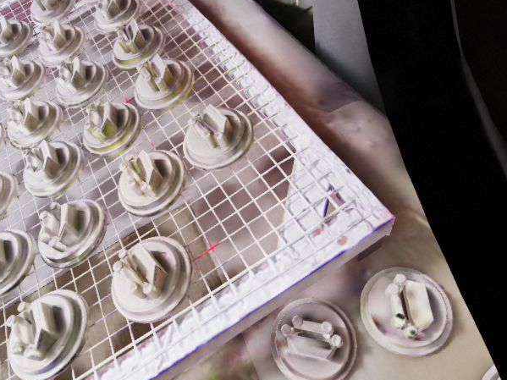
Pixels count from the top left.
Edge to edge, how wide is the white disc at pixel 146,298, in centimeters? No need to be exact. Spell it out. six centimetres
how far apart the white disc at pixel 146,298 and the white wire tray at pixel 333,247
I need it in centimeters. No need to be exact. Spell it out. fourteen centimetres
